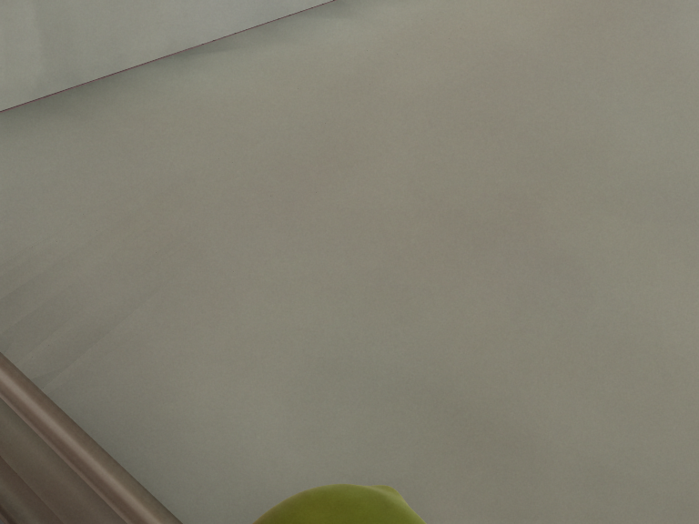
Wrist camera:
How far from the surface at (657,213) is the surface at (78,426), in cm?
approx 32.5 centimetres
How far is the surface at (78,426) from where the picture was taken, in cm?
The camera is 25.4 centimetres from the surface at (78,426).
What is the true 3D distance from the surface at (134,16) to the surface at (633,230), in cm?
Estimated: 34.7 centimetres.
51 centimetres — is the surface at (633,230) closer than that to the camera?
Yes.
